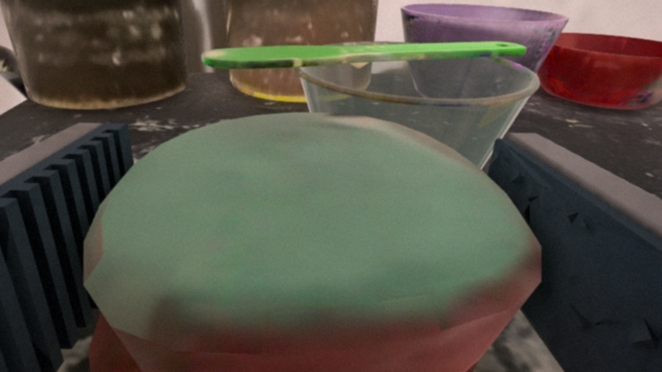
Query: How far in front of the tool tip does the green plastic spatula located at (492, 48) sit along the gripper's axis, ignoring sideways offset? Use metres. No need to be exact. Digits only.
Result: 0.12
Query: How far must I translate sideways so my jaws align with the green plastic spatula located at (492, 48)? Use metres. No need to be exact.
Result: right: 0.09
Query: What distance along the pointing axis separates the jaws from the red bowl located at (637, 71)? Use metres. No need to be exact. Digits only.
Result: 0.21
